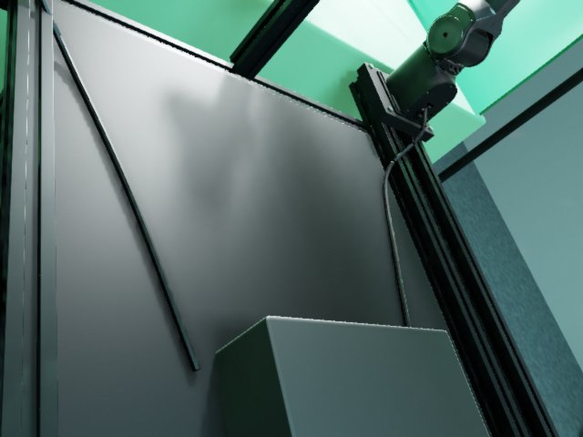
Please tell me the depth of the spot at x=207, y=170 as seen from the camera.
Options: 54.3 cm | 29.4 cm
54.3 cm
What's the 3D distance the spot at x=396, y=285 to the spot at x=207, y=170?
Options: 48.3 cm | 26.9 cm
26.9 cm
I'd like the distance from the camera to the spot at x=200, y=244.
Options: 48.3 cm | 228.2 cm | 105.0 cm
48.3 cm
From where the camera is, is the spot at x=132, y=197 the more distant one compared to the spot at x=503, y=3?
Options: No | Yes
No
Can you tell me whether the spot at x=62, y=289 or the spot at x=396, y=285 is closer to the camera?
Options: the spot at x=62, y=289 | the spot at x=396, y=285
the spot at x=62, y=289
